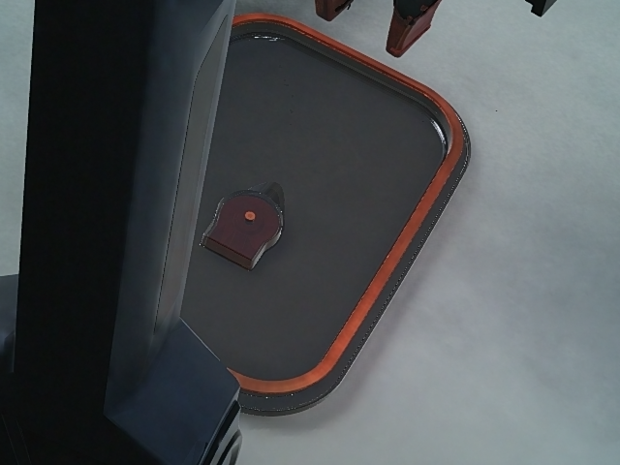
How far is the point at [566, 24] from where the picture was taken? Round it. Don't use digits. Ninety-four centimetres
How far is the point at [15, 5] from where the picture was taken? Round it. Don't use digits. Eighty-seven centimetres
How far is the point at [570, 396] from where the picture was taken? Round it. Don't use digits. Seventy-nine centimetres
